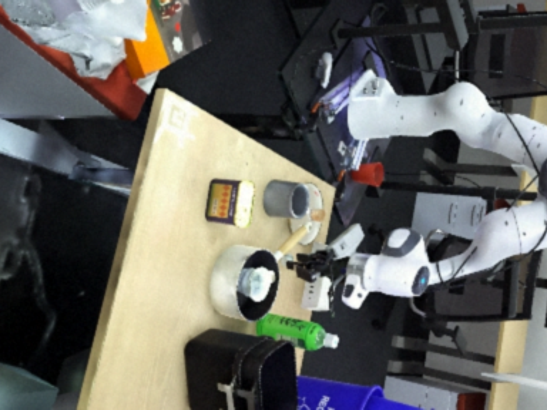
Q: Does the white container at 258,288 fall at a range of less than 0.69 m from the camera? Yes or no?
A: No.
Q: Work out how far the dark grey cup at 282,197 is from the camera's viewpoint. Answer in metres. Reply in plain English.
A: It's roughly 1.47 m from the lens.
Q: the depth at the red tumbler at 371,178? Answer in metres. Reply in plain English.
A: Looks like 1.88 m.
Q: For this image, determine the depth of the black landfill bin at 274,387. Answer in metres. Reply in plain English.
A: Its depth is about 1.31 m.
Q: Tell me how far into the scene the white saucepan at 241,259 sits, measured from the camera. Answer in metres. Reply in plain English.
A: Looks like 1.33 m.
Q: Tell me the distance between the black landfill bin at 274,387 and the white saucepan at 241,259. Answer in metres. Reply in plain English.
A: It comes to 0.28 m.
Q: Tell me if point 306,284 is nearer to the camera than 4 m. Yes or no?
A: Yes.
